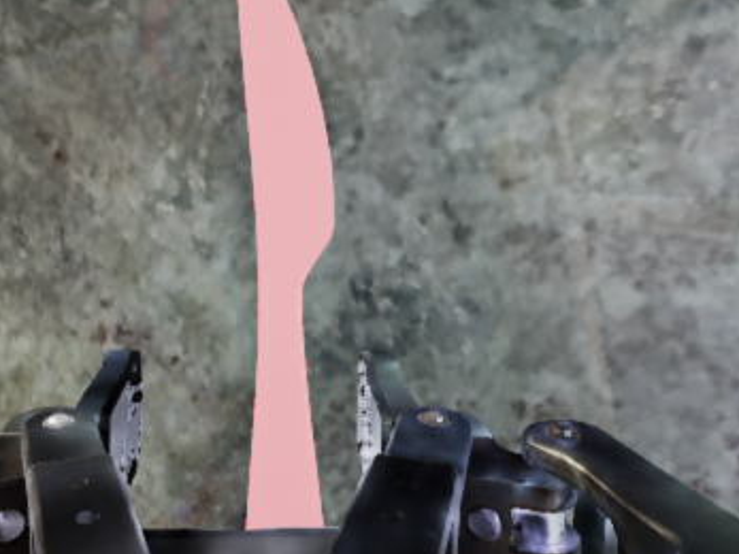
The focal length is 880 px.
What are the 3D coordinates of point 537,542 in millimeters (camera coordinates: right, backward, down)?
(25, -142, 40)

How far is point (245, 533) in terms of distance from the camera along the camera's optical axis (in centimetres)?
11.6

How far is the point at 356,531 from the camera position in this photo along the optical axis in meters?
0.104

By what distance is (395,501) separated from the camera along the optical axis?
0.111 metres

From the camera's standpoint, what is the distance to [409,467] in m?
0.120

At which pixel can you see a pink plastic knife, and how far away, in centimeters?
[284, 67], 21.9 centimeters

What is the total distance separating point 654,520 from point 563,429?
0.078ft

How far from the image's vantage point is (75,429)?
0.136 metres

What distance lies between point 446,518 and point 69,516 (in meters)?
0.045

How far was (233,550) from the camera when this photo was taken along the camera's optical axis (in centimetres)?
11.1

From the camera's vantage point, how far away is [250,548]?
111 mm

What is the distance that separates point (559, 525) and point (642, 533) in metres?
0.023

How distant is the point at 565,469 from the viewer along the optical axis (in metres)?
0.134

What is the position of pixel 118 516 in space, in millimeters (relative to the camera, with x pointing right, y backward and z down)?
(-30, -104, 29)
